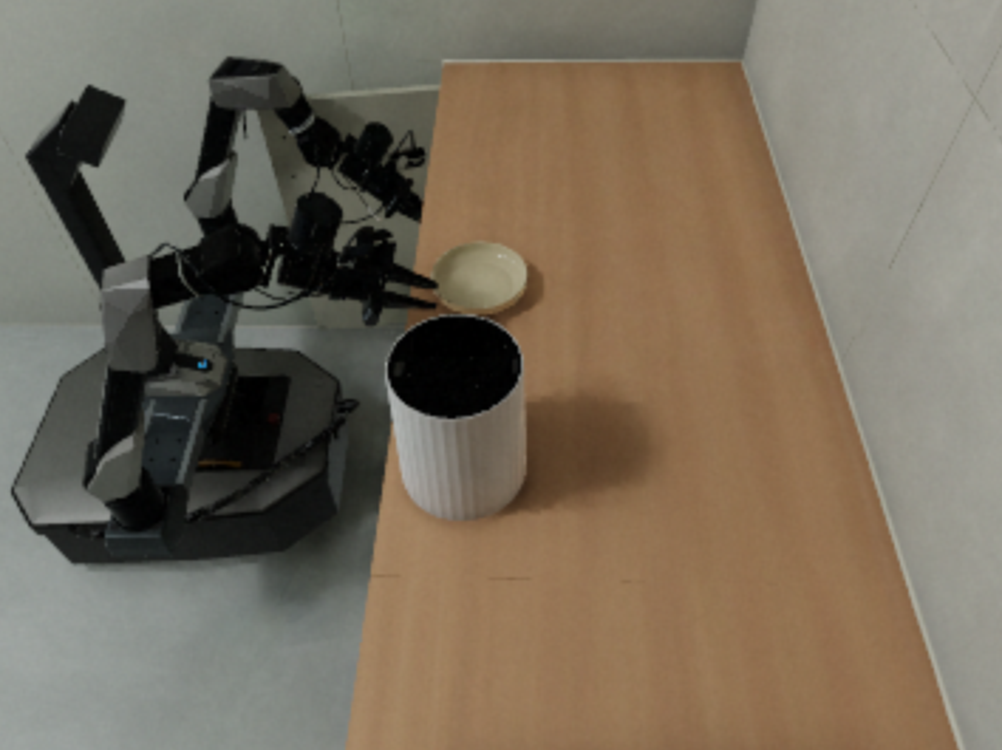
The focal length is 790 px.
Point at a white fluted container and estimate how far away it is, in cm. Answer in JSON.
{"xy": [431, 408], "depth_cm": 78.6}
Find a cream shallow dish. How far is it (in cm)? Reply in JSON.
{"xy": [499, 273], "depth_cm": 118.0}
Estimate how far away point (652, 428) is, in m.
1.002
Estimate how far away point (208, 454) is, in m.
1.741
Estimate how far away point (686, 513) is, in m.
0.924
